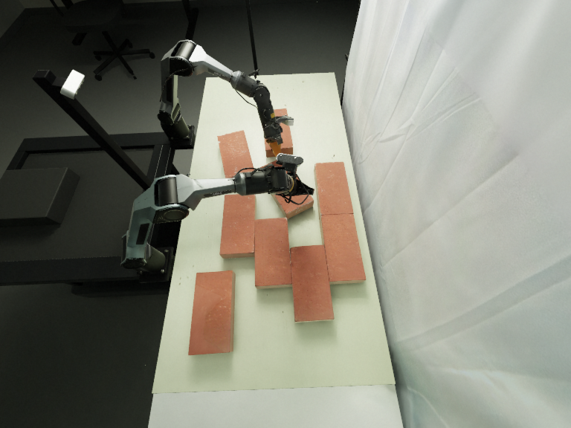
Quick sanity check: the large red brick at (239, 212) more than 47 cm out from the camera?
Yes
From this vantage point, how far off is the surface at (107, 210)?
Roughly 98.4 cm from the viewpoint.
What's the distance from my viewpoint to the surface at (82, 336)?
It's roughly 144.8 cm from the lens.
Check the photo: how much farther is the surface at (70, 296) than the surface at (90, 143)?
43.1 cm more distance.
What's the spatial distance between the large red brick at (239, 212) and the surface at (155, 422)?
That's roughly 64.6 cm.
I want to know how far the surface at (262, 364) is from the camera.
Somewhere near 72.3 cm.
Find the depth of the surface at (127, 170).
Around 82.2 cm.
Say the depth of the surface at (155, 422).
66.7 cm or so.
